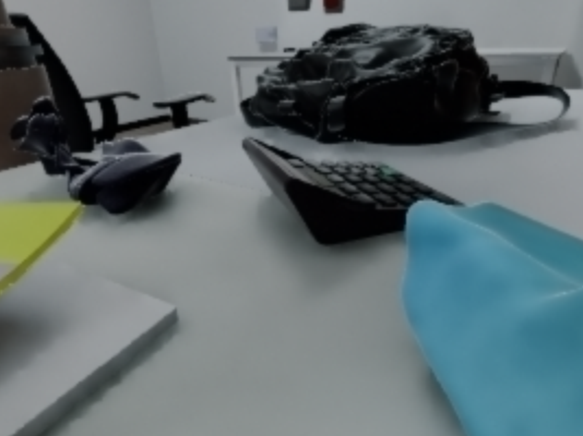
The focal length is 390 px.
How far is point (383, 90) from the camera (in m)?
0.450
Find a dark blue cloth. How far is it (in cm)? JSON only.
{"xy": [127, 188], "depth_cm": 30.2}
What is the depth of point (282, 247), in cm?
25.0
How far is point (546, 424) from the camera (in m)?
0.096
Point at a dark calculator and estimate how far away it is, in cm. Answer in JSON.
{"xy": [387, 190], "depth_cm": 27.8}
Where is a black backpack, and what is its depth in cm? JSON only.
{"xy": [324, 101], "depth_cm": 47.0}
